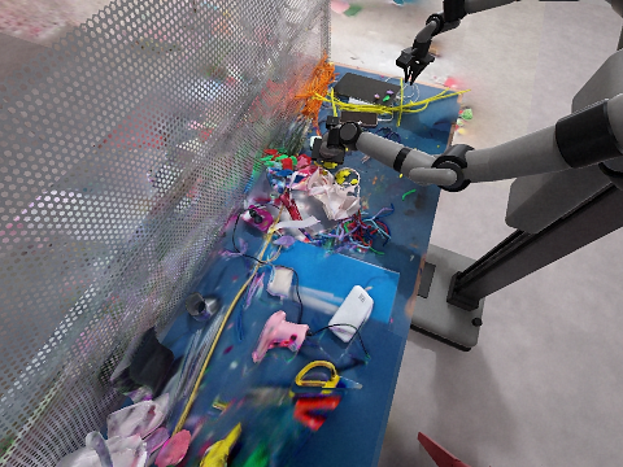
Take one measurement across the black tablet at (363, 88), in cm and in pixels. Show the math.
Physical span ≈ 25.8 cm
Endpoints: (337, 82), (395, 97)
Apparent span = sqrt((395 - 337)^2 + (97 - 82)^2) = 60 px
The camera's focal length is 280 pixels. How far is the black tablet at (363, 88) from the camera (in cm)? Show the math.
Depth = focal length * physical span / apparent span = 280 * 25.8 / 60 = 120.4 cm
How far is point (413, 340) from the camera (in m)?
1.548
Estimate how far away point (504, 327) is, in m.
1.578
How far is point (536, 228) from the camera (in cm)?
76.9
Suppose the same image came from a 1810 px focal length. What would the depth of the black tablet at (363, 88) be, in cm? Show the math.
Depth = focal length * physical span / apparent span = 1810 * 25.8 / 60 = 778.3 cm
